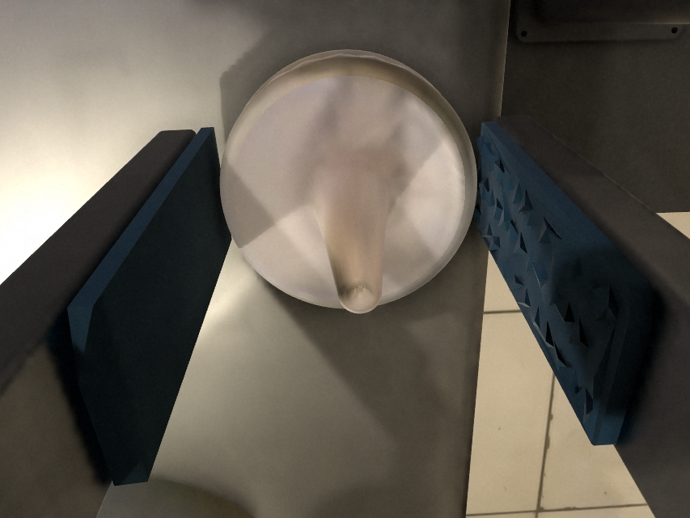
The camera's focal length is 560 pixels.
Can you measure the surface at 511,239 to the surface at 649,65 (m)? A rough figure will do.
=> 0.65 meters.
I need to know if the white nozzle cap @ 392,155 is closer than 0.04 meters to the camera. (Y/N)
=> N.
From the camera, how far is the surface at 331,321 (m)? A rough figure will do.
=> 0.12 meters.
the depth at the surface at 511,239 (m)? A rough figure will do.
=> 0.08 meters.
